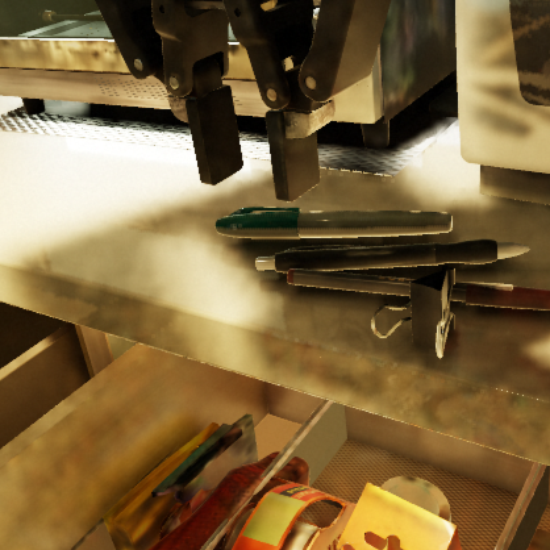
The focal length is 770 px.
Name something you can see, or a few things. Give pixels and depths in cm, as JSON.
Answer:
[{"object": "black pen", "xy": [429, 255], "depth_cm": 40.0}, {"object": "marker", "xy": [433, 221], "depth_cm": 42.2}]

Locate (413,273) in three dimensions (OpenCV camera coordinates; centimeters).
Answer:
(7.4, -0.1, 40.7)

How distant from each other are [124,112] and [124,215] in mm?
245

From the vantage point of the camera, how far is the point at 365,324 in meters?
0.370

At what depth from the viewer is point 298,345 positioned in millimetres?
369

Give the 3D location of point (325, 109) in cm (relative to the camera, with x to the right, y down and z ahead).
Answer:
(1.9, -6.0, 28.2)

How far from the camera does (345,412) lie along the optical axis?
58.3 cm

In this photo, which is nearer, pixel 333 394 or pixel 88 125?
pixel 333 394

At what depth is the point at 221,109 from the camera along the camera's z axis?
316 millimetres

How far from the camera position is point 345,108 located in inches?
20.91

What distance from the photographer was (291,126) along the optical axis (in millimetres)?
282

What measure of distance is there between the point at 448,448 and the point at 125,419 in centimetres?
22.5

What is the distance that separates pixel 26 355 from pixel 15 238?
0.254 ft

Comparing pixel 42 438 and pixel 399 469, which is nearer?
pixel 42 438

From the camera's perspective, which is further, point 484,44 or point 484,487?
point 484,487

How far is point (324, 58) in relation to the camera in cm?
25.2

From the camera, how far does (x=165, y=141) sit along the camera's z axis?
0.644m

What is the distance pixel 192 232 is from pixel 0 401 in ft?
0.539
